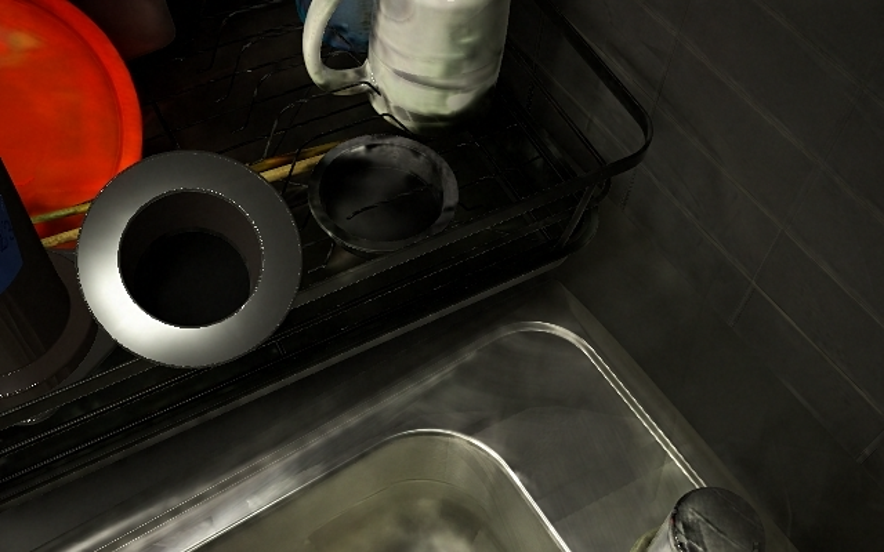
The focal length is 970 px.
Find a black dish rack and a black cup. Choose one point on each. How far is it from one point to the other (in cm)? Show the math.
Black dish rack: pixel (583, 202), depth ≈ 47.3 cm
Black cup: pixel (375, 184), depth ≈ 49.6 cm
Difference across the image ≈ 10.4 cm
Depth difference = 49.6 - 47.3 = 2.3 cm
Total distance = √(difference across the image² + depth difference²) = √(10.4² + 2.3²) = 10.7 cm
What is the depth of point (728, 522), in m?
0.420
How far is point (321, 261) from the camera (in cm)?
54.5
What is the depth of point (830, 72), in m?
0.407
